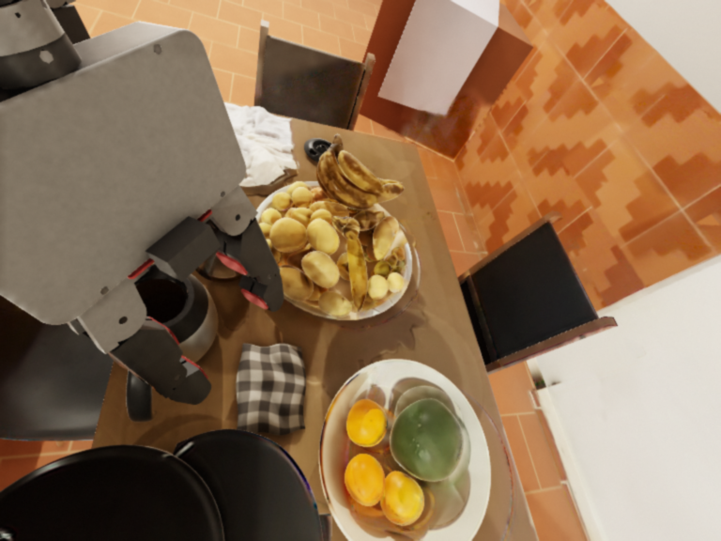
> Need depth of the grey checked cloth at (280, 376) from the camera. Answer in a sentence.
That's 51 cm.
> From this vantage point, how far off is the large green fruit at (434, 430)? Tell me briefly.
Depth: 47 cm.
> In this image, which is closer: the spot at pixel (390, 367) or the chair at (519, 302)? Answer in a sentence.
The spot at pixel (390, 367) is in front.
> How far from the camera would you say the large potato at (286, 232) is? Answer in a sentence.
The depth is 55 cm.
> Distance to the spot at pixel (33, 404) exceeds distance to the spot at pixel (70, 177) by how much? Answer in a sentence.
The spot at pixel (33, 404) is 45 cm farther back.
